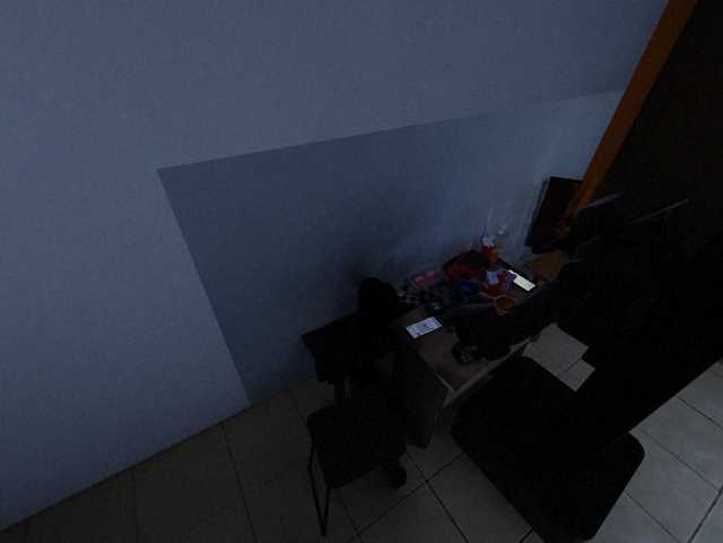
Measured from the camera, pixel (606,455) is 1.36 meters away.
The pink tissue pack at (435,282) and the stool at (353,431) differ in depth, and the closer of them is the stool.
Pixel (81,203) is at a depth of 0.89 meters.
Seen from the camera, of pixel (78,489) and pixel (547,146) the further one is pixel (547,146).
